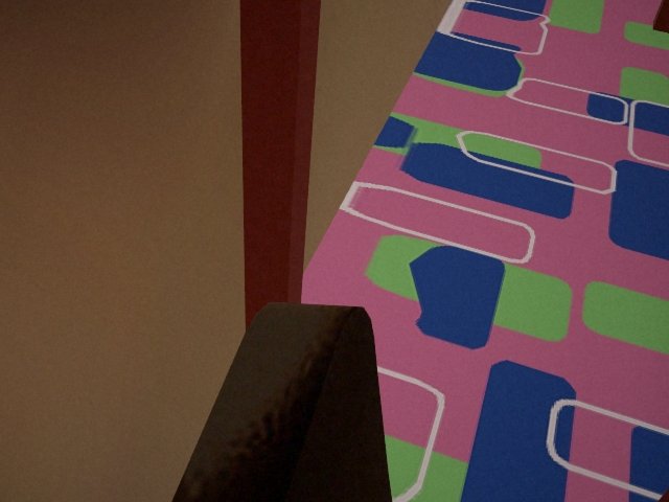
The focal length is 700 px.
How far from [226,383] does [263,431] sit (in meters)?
0.03

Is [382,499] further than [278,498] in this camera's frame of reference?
Yes

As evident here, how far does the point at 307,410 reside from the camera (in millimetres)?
205

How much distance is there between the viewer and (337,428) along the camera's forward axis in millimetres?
226

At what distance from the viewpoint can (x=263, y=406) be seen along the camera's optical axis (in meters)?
0.21

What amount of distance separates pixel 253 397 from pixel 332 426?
0.03 meters

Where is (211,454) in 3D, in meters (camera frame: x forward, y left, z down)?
(0.206, 0.036, 0.060)

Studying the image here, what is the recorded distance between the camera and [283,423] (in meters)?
0.20

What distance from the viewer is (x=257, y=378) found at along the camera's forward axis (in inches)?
8.69

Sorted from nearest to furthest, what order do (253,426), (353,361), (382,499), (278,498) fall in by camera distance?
(278,498) < (253,426) < (353,361) < (382,499)

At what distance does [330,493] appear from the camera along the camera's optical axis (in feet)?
0.73

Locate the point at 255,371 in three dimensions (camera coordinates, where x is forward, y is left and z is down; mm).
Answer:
(223, 25, 38)

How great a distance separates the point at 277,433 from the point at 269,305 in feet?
0.19

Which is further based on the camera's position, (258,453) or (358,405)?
(358,405)

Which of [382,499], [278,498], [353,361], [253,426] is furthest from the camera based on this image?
[382,499]

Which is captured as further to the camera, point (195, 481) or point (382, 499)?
point (382, 499)

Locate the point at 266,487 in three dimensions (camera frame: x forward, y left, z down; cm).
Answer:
(19.1, 1.9, 6.4)

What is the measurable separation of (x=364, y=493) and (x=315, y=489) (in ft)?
0.18

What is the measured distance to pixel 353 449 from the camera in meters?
0.24

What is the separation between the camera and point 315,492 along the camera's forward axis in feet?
0.69

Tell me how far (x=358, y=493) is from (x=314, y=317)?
0.07m

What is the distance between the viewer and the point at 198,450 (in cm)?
20.9
